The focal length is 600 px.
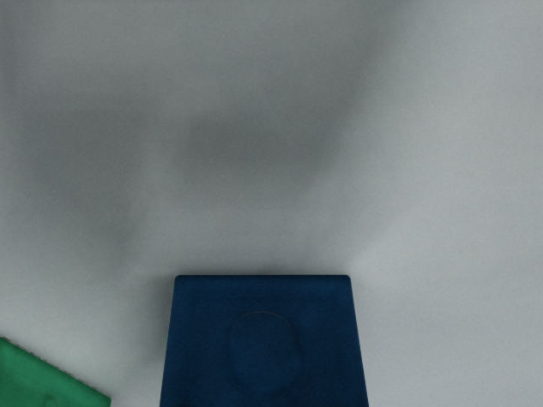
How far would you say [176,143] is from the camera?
150 millimetres

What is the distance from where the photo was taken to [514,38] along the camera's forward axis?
131mm

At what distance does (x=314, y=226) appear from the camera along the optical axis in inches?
6.73

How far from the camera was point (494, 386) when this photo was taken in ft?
0.763

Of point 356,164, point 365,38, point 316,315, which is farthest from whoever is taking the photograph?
point 316,315

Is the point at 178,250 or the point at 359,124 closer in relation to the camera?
the point at 359,124

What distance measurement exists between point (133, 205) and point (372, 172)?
65mm

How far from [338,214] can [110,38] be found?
0.249 feet

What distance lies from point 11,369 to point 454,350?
15.4 cm

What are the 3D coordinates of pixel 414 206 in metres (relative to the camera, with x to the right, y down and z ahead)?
(0.039, 0.001, 0.166)

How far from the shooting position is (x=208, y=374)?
0.531 ft

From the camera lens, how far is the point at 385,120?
14.6cm

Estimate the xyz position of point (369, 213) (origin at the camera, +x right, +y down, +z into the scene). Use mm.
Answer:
(27, 3, 168)

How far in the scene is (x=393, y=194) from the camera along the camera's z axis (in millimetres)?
163

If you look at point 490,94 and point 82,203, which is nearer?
point 490,94

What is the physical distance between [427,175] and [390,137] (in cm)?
1.7

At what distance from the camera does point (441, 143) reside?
5.93 inches

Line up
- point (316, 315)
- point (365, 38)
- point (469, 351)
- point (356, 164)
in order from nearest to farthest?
point (365, 38) → point (356, 164) → point (316, 315) → point (469, 351)

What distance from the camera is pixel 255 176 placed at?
158 mm

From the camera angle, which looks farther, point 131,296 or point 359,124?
point 131,296

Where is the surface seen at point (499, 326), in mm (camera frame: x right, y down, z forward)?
(78, 42, 205)

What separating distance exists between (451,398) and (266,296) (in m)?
0.106

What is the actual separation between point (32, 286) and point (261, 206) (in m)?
0.080
